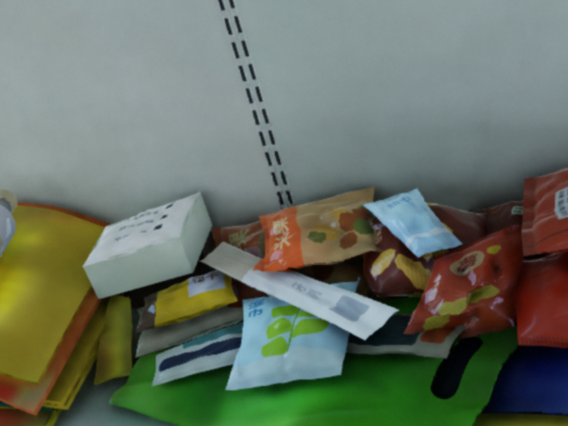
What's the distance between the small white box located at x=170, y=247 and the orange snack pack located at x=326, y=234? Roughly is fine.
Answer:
Approximately 16 cm
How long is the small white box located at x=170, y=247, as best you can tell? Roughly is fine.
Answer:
Approximately 15 cm
